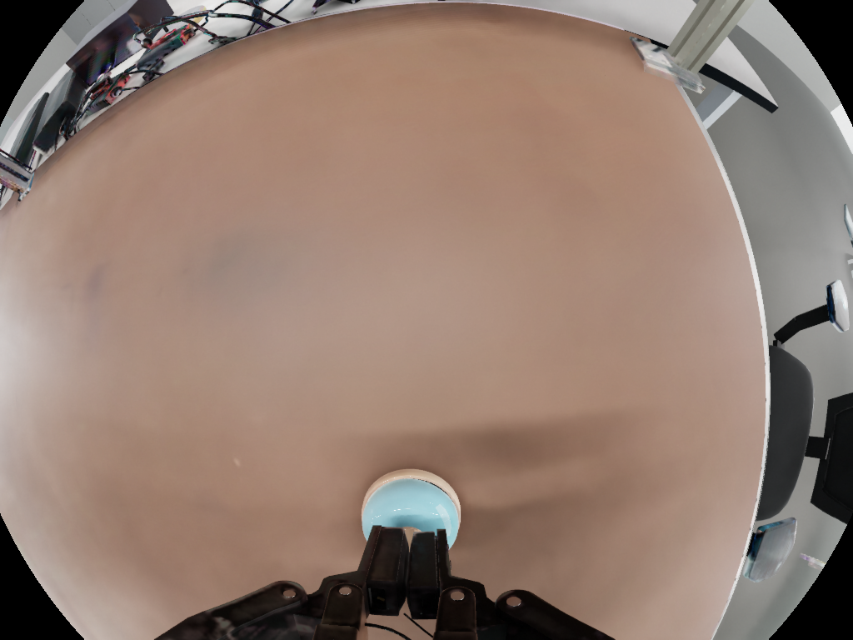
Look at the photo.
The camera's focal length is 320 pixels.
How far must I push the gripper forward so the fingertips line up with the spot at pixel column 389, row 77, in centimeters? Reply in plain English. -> Along the gripper's pointing direction, the spot at pixel column 389, row 77 lies ahead of the fingertips by 6.3 centimeters.
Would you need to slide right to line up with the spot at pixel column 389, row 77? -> nope
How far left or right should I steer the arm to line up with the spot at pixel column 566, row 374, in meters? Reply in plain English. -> The side-to-side move that centers the gripper on the spot at pixel column 566, row 374 is 0.102 meters to the right.
